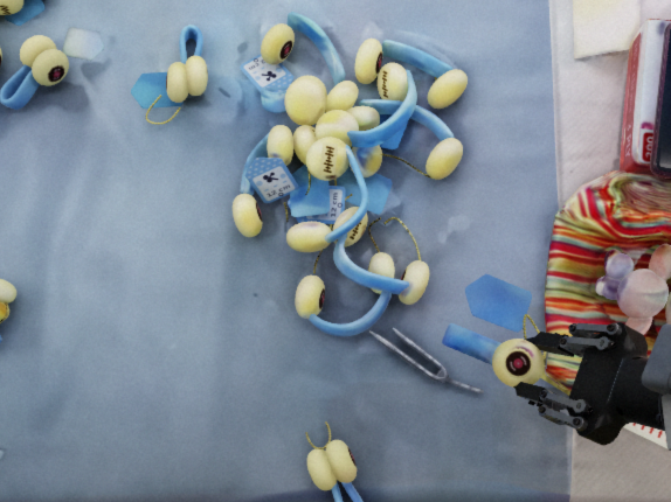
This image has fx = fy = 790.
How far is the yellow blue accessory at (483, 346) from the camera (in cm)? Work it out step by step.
True span ~ 9.1 cm
Endpoints: (447, 328), (542, 375)
Span in pixels = sqrt((542 - 447)**2 + (375 - 328)**2) = 106 px
Depth = focal length * true span / span in pixels = 790 * 9.1 / 106 = 67.8 cm
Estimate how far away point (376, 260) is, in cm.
80.2
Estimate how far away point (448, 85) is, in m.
0.828
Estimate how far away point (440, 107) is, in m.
0.849
